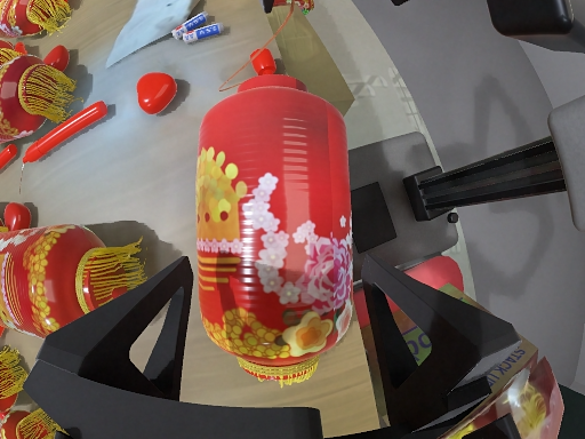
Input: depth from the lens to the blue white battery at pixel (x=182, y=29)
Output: About 22.0 cm
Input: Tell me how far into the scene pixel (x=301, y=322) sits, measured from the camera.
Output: About 12.5 cm
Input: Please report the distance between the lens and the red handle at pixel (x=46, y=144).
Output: About 19.5 cm
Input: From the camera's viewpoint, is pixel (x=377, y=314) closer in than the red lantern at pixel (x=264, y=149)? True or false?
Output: True
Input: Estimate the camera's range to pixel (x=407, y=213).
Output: About 81.6 cm
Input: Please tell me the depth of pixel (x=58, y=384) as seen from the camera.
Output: About 3.1 cm
